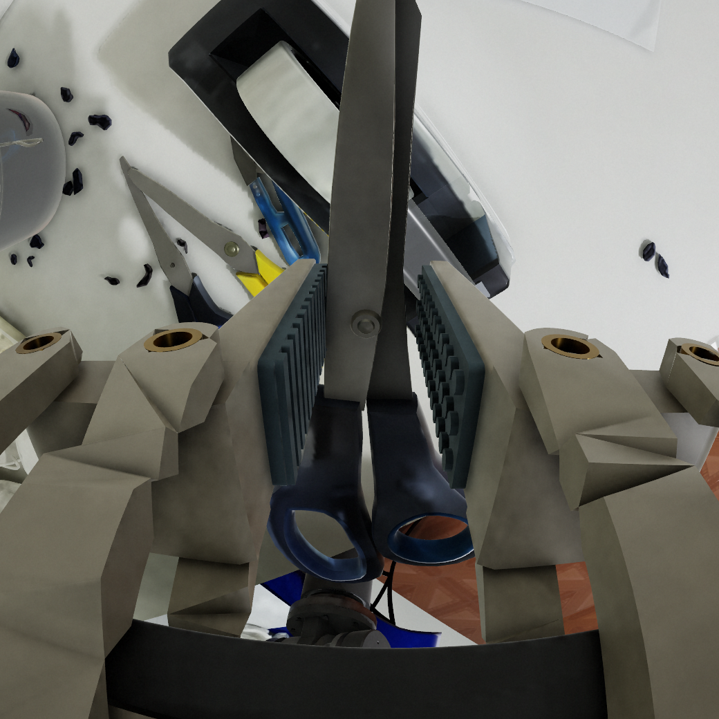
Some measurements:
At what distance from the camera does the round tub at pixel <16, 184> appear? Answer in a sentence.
That's 8.0 inches.
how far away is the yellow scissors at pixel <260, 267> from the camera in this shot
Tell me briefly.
Estimated at 10.6 inches.
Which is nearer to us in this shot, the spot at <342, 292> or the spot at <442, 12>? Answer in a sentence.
I'd say the spot at <342, 292>.
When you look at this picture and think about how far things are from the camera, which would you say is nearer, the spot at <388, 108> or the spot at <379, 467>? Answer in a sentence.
The nearer one is the spot at <388, 108>.
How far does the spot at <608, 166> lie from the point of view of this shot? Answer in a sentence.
It's 8.8 inches away.
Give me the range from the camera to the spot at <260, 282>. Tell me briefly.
Around 10.8 inches.
